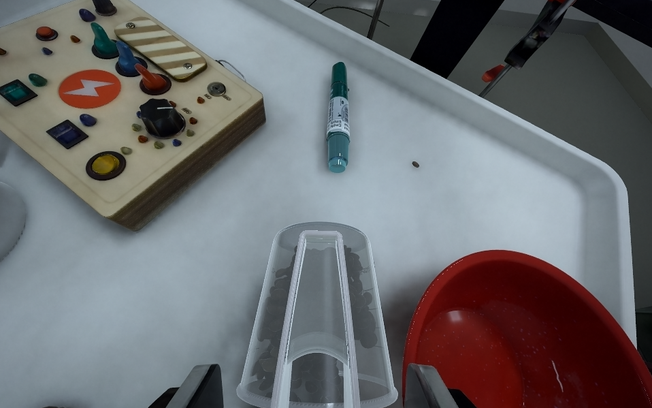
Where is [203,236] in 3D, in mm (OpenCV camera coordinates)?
(-97, 25, 179)

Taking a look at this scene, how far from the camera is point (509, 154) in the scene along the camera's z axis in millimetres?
272

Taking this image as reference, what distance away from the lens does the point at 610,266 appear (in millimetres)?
210

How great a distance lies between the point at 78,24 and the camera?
7.84 inches

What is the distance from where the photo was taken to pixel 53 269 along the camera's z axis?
154mm

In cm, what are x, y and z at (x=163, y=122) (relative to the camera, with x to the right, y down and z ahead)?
(-11.6, -5.8, 16.2)

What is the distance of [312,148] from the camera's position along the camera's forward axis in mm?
228

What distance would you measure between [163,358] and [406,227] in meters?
0.21

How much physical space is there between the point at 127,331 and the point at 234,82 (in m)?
0.21

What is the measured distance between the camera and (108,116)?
0.561 feet

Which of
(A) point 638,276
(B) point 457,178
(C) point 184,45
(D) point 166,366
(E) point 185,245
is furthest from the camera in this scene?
(A) point 638,276

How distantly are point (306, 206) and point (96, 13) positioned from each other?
25.8cm

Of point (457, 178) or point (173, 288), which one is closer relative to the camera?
point (173, 288)

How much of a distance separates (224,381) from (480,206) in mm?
269

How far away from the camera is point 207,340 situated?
153mm

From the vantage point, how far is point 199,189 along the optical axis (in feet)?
0.63
